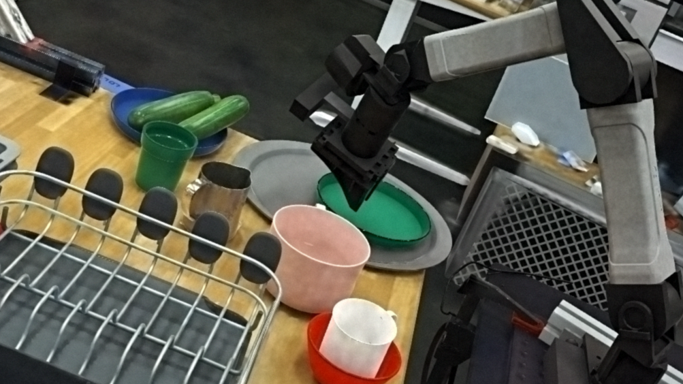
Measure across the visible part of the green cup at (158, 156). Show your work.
Real size ≈ 6.5 cm
Edge pixels: (139, 153), (187, 161)
Size in pixels = sqrt((187 - 139)^2 + (161 - 153)^2) = 49 px
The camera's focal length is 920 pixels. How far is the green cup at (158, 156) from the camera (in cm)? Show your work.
Distance = focal length * real size / size in pixels = 920 * 6.5 / 49 = 122.0 cm
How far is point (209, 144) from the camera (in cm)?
142.1
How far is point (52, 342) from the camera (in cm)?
88.1
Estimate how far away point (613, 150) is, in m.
0.987
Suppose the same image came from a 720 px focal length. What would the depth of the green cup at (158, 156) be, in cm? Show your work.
Distance = focal length * real size / size in pixels = 720 * 6.5 / 49 = 95.5 cm
